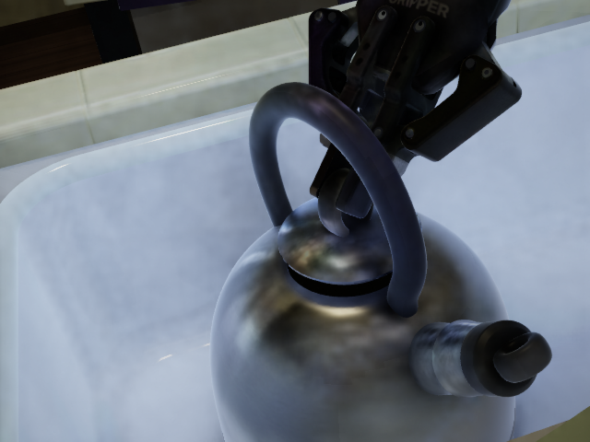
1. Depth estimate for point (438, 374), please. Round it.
42 cm
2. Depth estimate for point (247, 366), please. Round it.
47 cm
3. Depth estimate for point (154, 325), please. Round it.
63 cm
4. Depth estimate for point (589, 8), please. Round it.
63 cm
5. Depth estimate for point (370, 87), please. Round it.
45 cm
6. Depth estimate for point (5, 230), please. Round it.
52 cm
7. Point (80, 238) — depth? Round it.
58 cm
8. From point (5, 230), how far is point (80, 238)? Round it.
7 cm
